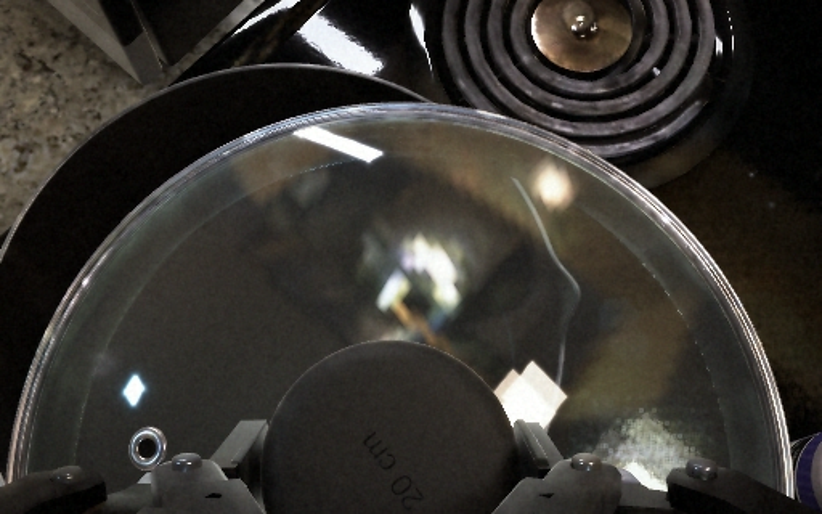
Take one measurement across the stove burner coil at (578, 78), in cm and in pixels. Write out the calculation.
Actual span: about 13.8 cm
Edge pixels: (452, 78), (718, 78)
Apparent span = 718 - 452 = 266 px
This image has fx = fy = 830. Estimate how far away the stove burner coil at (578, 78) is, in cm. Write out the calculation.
Distance from the camera = focal length * actual span / apparent span = 830 * 13.8 / 266 = 43.1 cm
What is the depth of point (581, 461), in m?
0.141
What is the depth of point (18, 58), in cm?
51.4
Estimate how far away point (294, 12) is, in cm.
45.2
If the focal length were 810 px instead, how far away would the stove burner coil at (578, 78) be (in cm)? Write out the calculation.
Distance from the camera = focal length * actual span / apparent span = 810 * 13.8 / 266 = 42.0 cm
